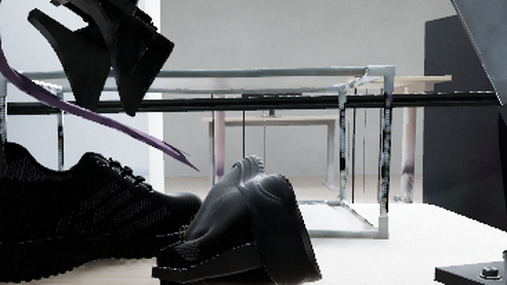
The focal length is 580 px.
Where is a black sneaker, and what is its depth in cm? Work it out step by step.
Position in the image: (245, 212)
Edge pixels: (156, 261), (300, 212)
Apparent size = √((300 − 156)² + (261 − 212)²) = 152 px
True size ≈ 11.7 cm
Distance = focal length × true size / apparent size = 580 × 11.7 / 152 = 44.6 cm
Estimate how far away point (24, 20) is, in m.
2.250
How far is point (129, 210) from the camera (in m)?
0.574
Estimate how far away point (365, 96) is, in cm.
161.2
